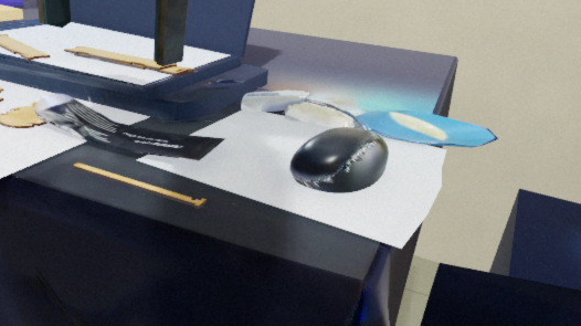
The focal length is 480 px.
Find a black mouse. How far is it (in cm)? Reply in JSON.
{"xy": [339, 151], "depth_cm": 33.5}
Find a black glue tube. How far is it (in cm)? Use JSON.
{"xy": [71, 112], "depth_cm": 40.6}
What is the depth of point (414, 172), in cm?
37.7
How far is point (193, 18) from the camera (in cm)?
61.2
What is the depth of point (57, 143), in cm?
38.4
